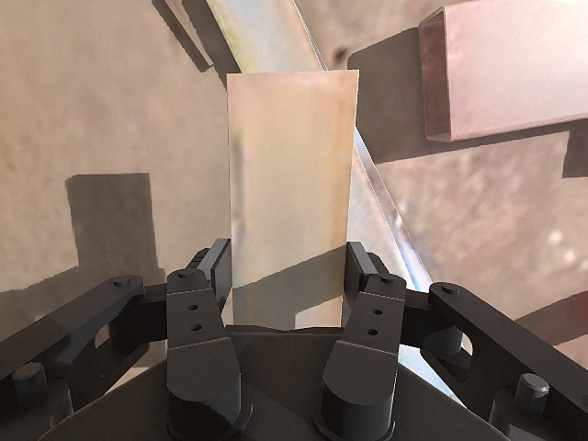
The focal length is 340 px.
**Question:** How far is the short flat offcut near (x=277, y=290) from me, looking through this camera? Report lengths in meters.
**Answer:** Around 0.155 meters.

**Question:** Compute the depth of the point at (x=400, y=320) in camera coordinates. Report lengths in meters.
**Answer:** Its depth is about 0.080 meters.

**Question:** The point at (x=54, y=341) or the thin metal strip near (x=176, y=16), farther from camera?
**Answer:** The thin metal strip near (x=176, y=16) is deeper.

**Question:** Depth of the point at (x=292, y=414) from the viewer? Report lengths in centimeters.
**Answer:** The depth is 6.0 centimeters.

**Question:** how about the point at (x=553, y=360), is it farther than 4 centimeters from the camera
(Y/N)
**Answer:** Y.

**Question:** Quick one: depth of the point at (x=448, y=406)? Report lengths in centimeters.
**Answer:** The depth is 6.3 centimeters.

